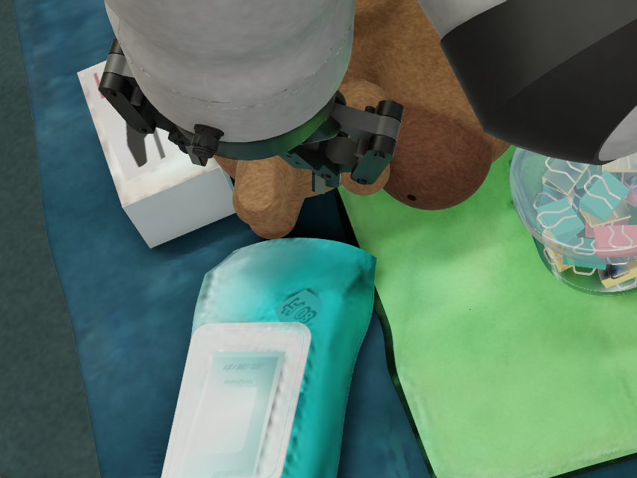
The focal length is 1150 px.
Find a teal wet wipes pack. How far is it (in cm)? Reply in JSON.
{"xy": [256, 325], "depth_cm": 68.3}
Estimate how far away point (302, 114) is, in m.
0.430
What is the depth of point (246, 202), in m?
0.659
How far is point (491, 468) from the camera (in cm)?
64.6
